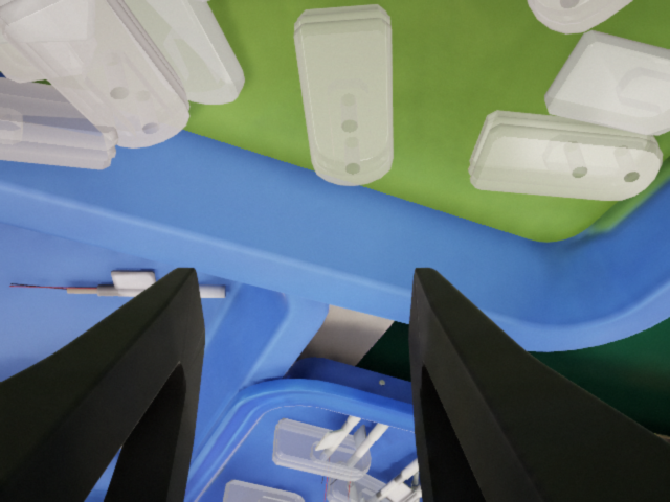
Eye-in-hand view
How much distance separates the camera from the tagged rod located at [127, 286]?
1) 9.6 cm
2) 25.2 cm
3) 15.6 cm
4) 6.0 cm
=> 2)
How much distance separates the camera from point [293, 475]?
1) 77.1 cm
2) 37.9 cm
=> 2)
How much distance separates the camera from the translucent housing located at [362, 100]?
1) 45.3 cm
2) 26.8 cm
3) 15.8 cm
=> 3)
How much distance separates the camera from point [406, 76]?
1) 10.9 cm
2) 25.1 cm
3) 16.5 cm
4) 38.2 cm
=> 3)
